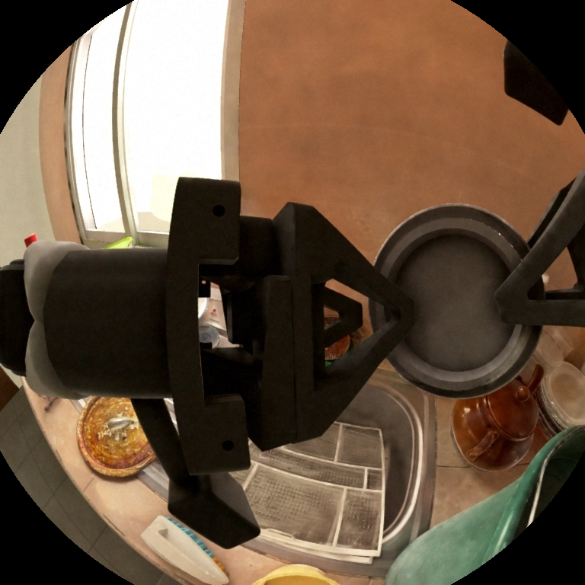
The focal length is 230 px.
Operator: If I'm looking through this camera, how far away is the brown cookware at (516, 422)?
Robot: 19.9 cm
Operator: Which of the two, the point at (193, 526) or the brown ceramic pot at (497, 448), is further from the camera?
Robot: the brown ceramic pot at (497, 448)
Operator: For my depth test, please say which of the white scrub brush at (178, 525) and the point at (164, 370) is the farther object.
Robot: the white scrub brush at (178, 525)
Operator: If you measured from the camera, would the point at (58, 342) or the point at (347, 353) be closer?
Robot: the point at (58, 342)
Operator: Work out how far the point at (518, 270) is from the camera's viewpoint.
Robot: 6.0 cm
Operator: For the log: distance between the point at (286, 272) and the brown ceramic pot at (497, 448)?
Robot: 44.4 cm
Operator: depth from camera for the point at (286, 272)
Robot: 6.1 cm
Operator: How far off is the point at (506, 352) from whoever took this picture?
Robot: 7.1 cm
